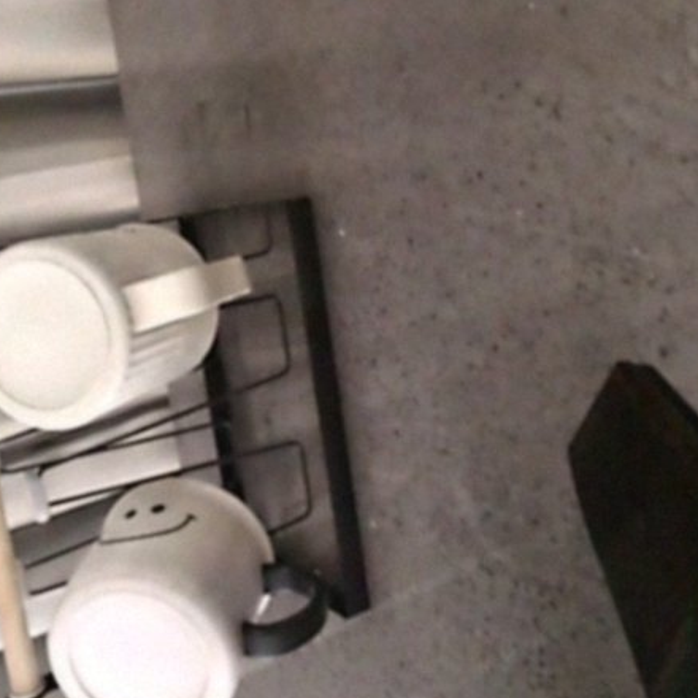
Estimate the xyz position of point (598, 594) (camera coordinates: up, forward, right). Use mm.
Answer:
(-88, 323, 88)

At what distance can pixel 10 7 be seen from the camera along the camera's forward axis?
49.6cm

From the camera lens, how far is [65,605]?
0.348m

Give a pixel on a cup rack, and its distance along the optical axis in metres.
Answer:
(0,548), 0.382 metres

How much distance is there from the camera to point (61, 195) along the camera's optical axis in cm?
54.3

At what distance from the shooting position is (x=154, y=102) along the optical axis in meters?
0.520

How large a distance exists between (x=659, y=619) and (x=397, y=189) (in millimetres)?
266

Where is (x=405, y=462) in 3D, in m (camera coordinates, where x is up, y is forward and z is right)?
(-0.052, 0.397, 0.024)

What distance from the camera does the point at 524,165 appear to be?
0.984ft

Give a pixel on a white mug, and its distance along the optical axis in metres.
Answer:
(159, 575), 0.343 metres

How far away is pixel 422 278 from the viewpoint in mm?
356

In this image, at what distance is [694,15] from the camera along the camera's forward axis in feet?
0.792

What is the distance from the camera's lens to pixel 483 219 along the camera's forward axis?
32.1 centimetres

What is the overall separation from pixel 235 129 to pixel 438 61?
0.162 meters

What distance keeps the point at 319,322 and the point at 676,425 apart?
31.5 cm
